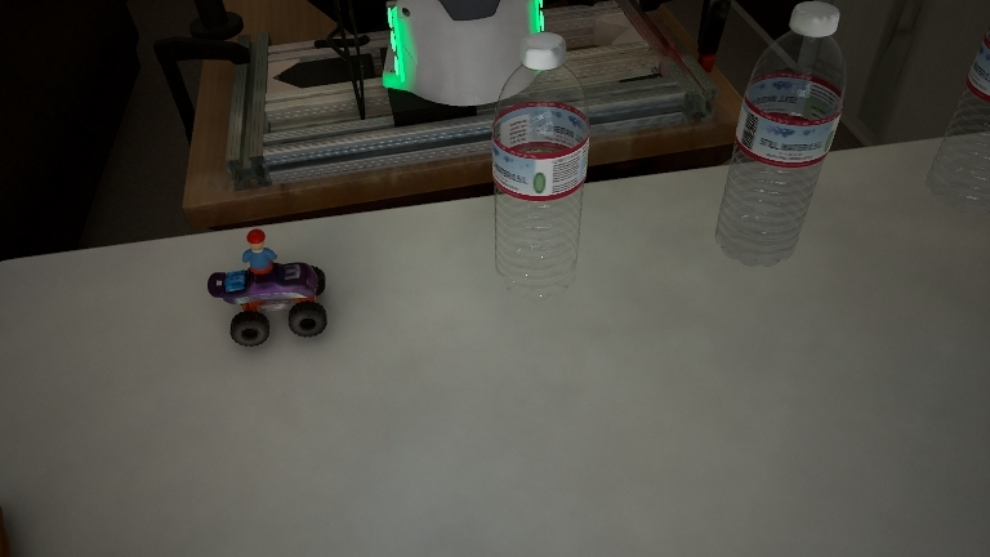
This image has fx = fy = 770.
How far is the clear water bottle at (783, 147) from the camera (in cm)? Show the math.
Actual size ≈ 6.1 cm
Endpoints: (735, 136), (825, 157)
Size in the image = sqrt((825 - 735)^2 + (157 - 136)^2) = 92 px
Depth = focal length * actual size / size in the image = 770 * 6.1 / 92 = 51.1 cm
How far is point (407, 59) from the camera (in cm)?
77.9
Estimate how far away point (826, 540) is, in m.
0.43
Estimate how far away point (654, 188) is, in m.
0.68
